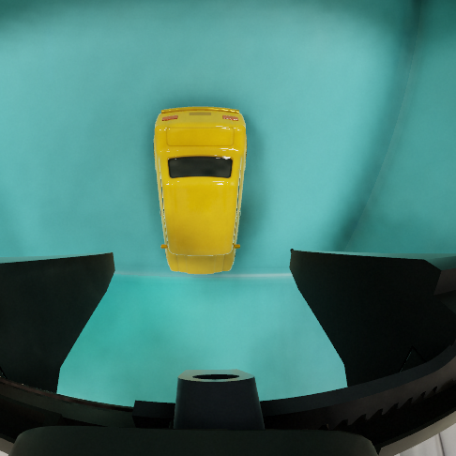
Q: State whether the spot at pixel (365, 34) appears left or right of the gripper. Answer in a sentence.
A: From the hand's current position, the spot at pixel (365, 34) is to the right.
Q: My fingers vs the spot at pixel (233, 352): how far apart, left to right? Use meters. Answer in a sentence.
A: Seen from the wrist camera, the spot at pixel (233, 352) is offset from the fingertips by 0.021 m to the right.
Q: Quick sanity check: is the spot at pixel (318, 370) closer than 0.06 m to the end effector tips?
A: no
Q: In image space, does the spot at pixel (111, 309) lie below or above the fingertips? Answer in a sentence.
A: In the photo, the spot at pixel (111, 309) is below the fingertips.
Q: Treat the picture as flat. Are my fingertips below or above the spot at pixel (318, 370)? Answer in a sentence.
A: In the picture, the fingertips are above the spot at pixel (318, 370).
